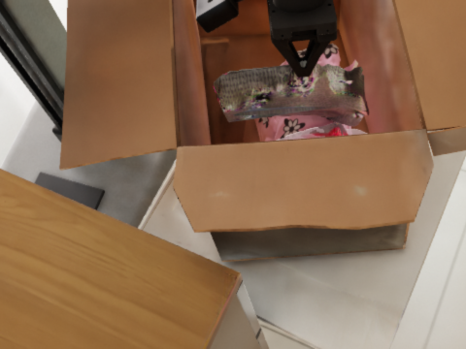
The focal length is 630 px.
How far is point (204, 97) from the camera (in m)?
0.978
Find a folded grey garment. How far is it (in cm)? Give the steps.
Position in the image: (242, 90)
Endpoints: (214, 90), (364, 96)
Apparent span = √((364 - 214)² + (96 - 90)²) = 150 px
Real span ≈ 18.2 cm
Depth = focal length · real span / apparent span = 630 · 18.2 / 150 = 76.4 cm
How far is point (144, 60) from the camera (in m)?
0.641
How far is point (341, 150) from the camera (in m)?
0.563
